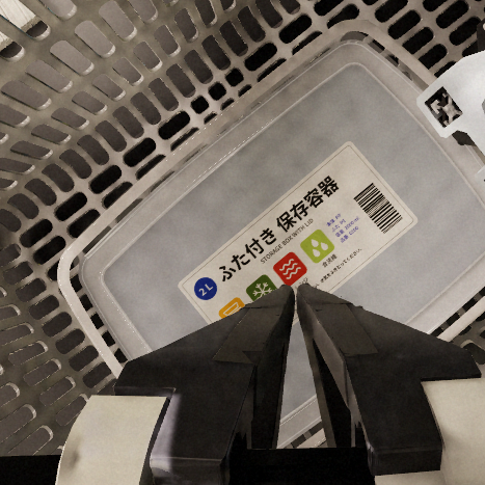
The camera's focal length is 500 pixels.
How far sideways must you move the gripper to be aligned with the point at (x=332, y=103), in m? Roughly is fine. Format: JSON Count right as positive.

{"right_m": 0.02}

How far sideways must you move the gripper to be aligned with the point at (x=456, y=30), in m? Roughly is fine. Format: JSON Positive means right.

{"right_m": 0.12}

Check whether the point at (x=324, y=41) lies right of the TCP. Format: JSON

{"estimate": true}

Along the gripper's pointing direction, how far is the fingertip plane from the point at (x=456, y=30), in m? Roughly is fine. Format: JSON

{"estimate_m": 0.23}

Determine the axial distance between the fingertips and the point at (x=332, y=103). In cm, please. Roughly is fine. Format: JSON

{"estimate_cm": 11}

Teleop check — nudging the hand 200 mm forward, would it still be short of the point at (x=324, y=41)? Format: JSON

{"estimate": false}

